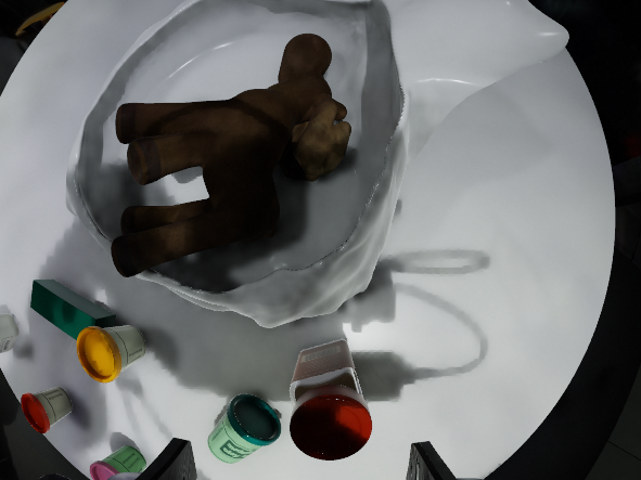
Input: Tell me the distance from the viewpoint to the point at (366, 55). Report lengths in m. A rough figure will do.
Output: Approx. 0.20 meters
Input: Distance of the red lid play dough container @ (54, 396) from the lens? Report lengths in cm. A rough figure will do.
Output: Approx. 22 centimeters
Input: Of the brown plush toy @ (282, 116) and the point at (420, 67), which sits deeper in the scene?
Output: The brown plush toy @ (282, 116)
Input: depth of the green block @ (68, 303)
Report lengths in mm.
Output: Approx. 214 millimeters
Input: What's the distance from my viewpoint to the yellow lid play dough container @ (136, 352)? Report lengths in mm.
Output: Approx. 222 millimeters
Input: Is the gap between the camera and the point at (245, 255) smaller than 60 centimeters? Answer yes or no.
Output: Yes
